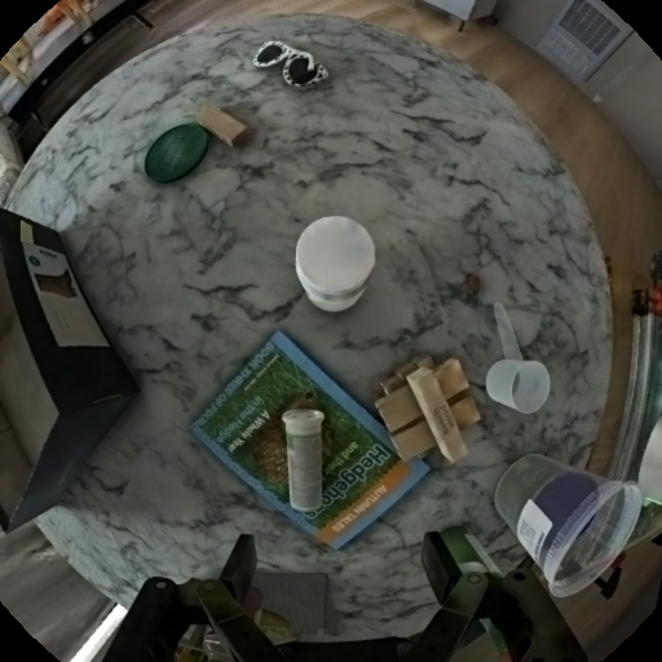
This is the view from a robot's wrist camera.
### How much distance separates the camera from the plastic cup at (533, 503)?
A: 413 mm B: 188 mm
B

### How far is the green lid at (164, 164) from me, looking through this camera?
A: 262 mm B: 120 mm
A

### camera to the wooden block at (427, 400) distance pls
A: 24 mm B: 194 mm C: 48 mm D: 96 mm
B

### Taking depth into account, what's the distance between the surface at (264, 153) and the surface at (395, 559)?
A: 257 mm B: 465 mm
B

